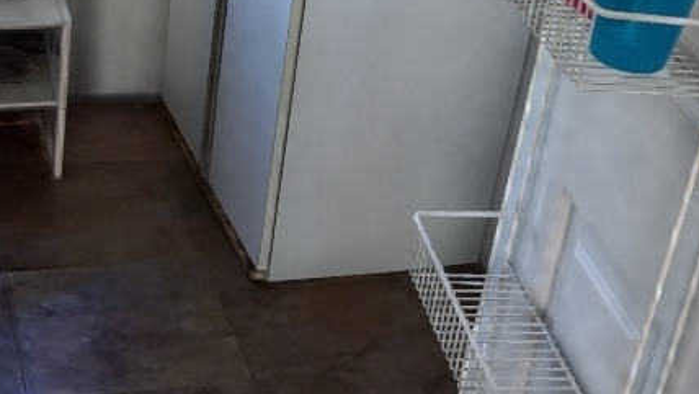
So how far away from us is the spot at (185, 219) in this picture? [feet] 6.9
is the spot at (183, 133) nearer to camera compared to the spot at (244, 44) No
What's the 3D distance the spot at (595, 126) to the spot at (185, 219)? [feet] 3.6
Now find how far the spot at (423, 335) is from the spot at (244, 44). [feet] 1.7
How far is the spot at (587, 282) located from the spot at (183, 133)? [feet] 4.2
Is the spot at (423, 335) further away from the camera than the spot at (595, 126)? Yes
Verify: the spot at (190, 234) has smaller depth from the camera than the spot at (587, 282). No
